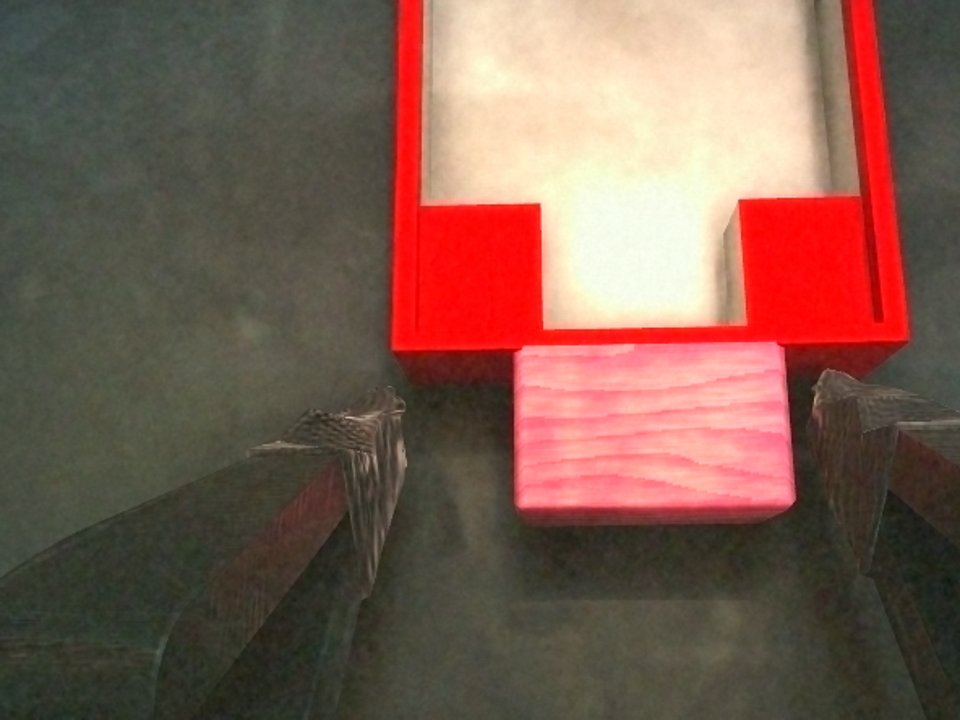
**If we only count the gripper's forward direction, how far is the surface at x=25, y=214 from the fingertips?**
Approx. 3.7 centimeters

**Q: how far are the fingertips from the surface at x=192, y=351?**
Approx. 7.2 centimeters

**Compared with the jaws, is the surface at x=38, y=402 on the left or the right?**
Left

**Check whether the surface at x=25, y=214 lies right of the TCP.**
No

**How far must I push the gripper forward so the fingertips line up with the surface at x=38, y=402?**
Approx. 1.1 centimeters

